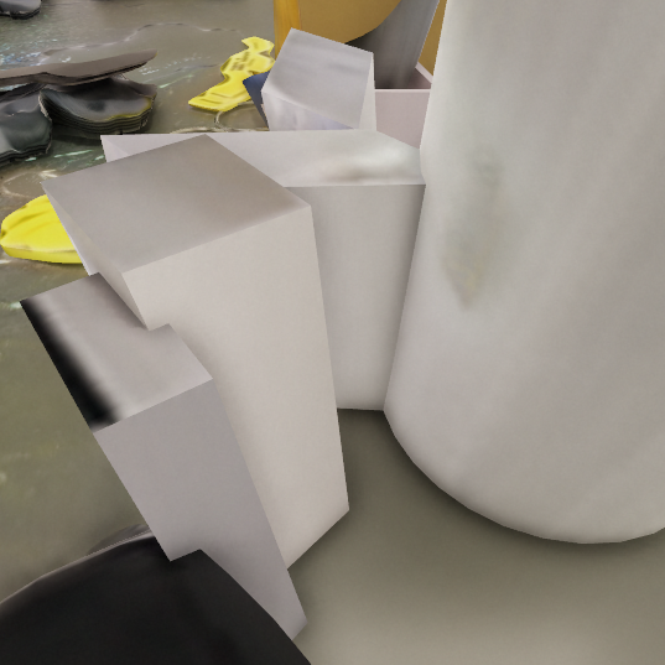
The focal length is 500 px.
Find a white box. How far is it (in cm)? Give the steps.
Location: (141, 380)
Opposite edges: (125, 487), (232, 427)
Size in pixels = √((232 − 125)² + (487 − 427)²) = 123 px
Actual size ≈ 2.3 cm
Distance from the camera = focal length × actual size / size in pixels = 500 × 2.3 / 123 = 9.3 cm
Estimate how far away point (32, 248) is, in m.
0.268
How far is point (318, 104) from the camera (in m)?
0.156
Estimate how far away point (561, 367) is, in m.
0.109
